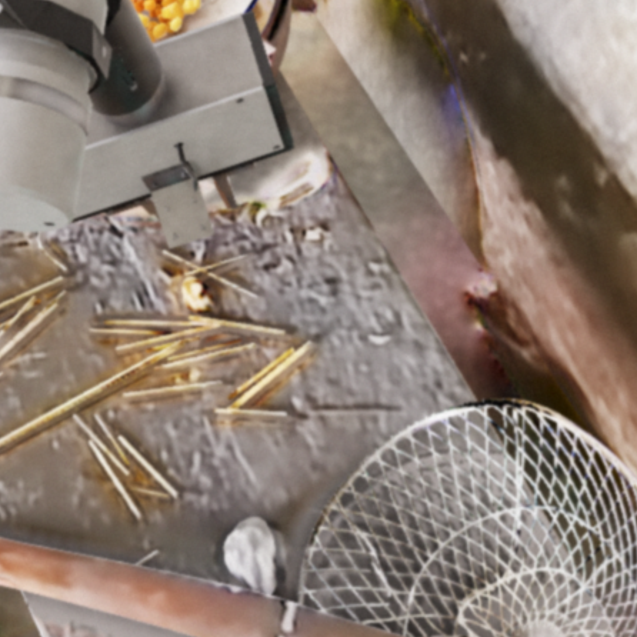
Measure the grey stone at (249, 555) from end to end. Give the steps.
Physical size: about 5.1 cm
Edge pixels: (248, 518), (251, 588)
Size in the image = sqrt((251 - 248)^2 + (588 - 518)^2) = 70 px
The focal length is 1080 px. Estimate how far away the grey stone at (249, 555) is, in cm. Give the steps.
Distance from the camera = focal length * physical size / size in the image = 1080 * 5.1 / 70 = 78.7 cm
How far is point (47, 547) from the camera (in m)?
0.816
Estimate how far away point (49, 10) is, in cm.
38.6
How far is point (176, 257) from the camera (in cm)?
89.0
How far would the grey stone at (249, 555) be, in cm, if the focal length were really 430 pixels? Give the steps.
Distance from the camera = focal length * physical size / size in the image = 430 * 5.1 / 70 = 31.3 cm
